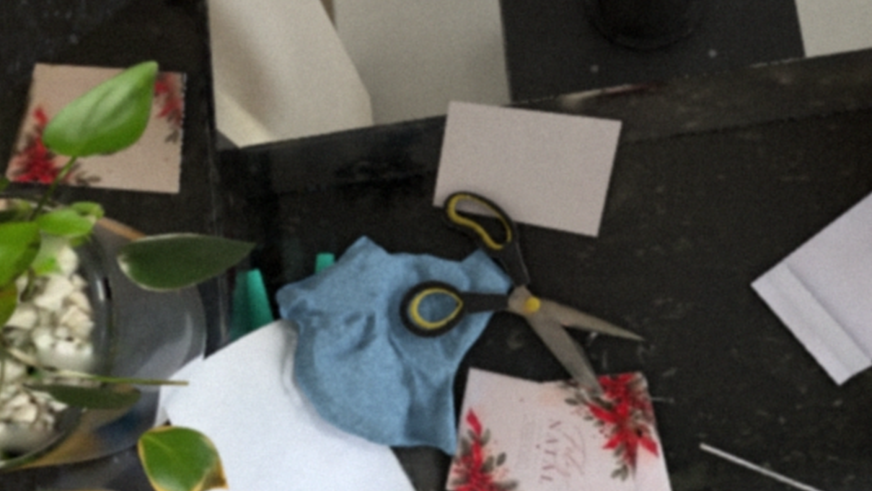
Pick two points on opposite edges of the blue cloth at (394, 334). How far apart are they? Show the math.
Real size ≈ 16.5 cm
Opposite edges: (277, 296), (461, 357)
Apparent size = √((461 − 277)² + (357 − 296)²) = 194 px
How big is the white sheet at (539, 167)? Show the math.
Real size ≈ 14.9 cm
Opposite edges: (441, 152), (609, 179)
Apparent size = √((609 − 441)² + (179 − 152)²) = 170 px
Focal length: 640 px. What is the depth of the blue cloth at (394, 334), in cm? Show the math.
Distance = focal length × real size / apparent size = 640 × 16.5 / 194 = 54.4 cm
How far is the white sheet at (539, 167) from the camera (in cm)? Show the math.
Distance = focal length × real size / apparent size = 640 × 14.9 / 170 = 56.1 cm
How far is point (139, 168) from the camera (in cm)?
52.8
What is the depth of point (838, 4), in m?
1.44
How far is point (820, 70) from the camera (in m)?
0.55
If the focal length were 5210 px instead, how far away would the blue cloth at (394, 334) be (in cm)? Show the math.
Distance = focal length × real size / apparent size = 5210 × 16.5 / 194 = 443.1 cm
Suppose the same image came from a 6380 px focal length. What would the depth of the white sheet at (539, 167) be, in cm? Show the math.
Distance = focal length × real size / apparent size = 6380 × 14.9 / 170 = 559.2 cm
